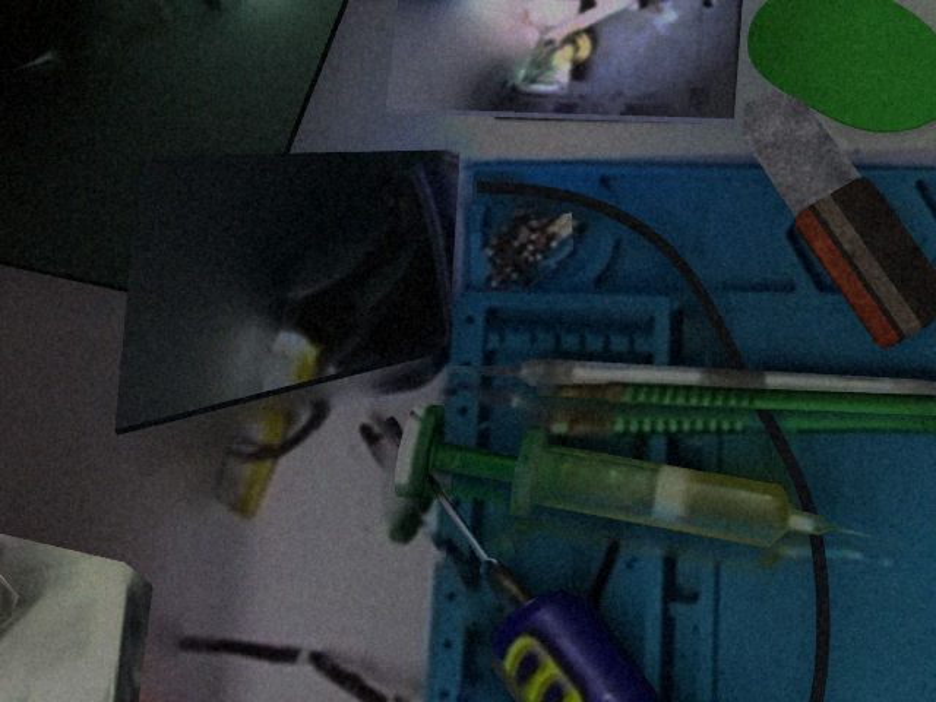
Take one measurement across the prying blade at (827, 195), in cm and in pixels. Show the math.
Actual span ≈ 9.7 cm
Edge pixels: (759, 96), (921, 329)
Span in pixels = √((921 - 759)² + (329 - 96)²) = 284 px
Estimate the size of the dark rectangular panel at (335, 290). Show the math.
Actual span ≈ 10.6 cm
Edge pixels: (127, 295), (451, 288)
Span in pixels = √((451 - 127)² + (295 - 288)²) = 324 px
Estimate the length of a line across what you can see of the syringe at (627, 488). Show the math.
Actual span ≈ 15.7 cm
Edge pixels: (399, 447), (897, 538)
Span in pixels = √((897 - 399)² + (538 - 447)²) = 506 px
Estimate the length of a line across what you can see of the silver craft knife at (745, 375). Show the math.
Actual span ≈ 15.3 cm
Edge pixels: (449, 369), (928, 380)
Span in pixels = √((928 - 449)² + (380 - 369)²) = 479 px
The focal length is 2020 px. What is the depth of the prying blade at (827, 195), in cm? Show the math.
Distance = focal length × actual span / span in pixels = 2020 × 9.7 / 284 = 69.0 cm
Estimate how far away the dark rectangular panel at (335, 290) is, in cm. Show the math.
Distance = focal length × actual span / span in pixels = 2020 × 10.6 / 324 = 66.1 cm
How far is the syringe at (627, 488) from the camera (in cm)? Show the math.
Distance = focal length × actual span / span in pixels = 2020 × 15.7 / 506 = 62.7 cm
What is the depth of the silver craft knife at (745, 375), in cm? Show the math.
Distance = focal length × actual span / span in pixels = 2020 × 15.3 / 479 = 64.5 cm
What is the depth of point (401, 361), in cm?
66.5
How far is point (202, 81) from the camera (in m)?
0.70
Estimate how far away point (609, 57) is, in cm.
69.2
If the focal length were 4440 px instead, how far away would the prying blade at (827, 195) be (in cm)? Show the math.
Distance = focal length × actual span / span in pixels = 4440 × 9.7 / 284 = 151.6 cm
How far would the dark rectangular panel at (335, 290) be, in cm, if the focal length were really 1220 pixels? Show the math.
Distance = focal length × actual span / span in pixels = 1220 × 10.6 / 324 = 39.9 cm
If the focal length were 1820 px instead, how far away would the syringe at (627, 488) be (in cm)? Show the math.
Distance = focal length × actual span / span in pixels = 1820 × 15.7 / 506 = 56.5 cm
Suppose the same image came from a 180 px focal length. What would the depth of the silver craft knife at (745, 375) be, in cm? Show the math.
Distance = focal length × actual span / span in pixels = 180 × 15.3 / 479 = 5.7 cm
